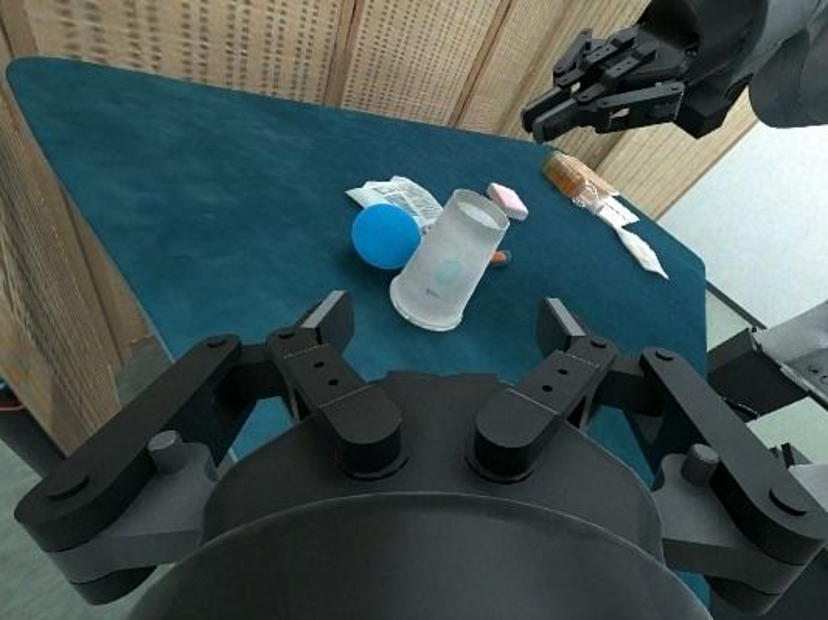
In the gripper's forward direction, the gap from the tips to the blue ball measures 5.4 in.
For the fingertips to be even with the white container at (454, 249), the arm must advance 4.0 in.
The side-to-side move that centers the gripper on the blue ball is 1.8 in to the left.
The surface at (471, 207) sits 5.7 in from the gripper's fingertips.
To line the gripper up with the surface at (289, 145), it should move 7.6 in to the left and 3.1 in up.
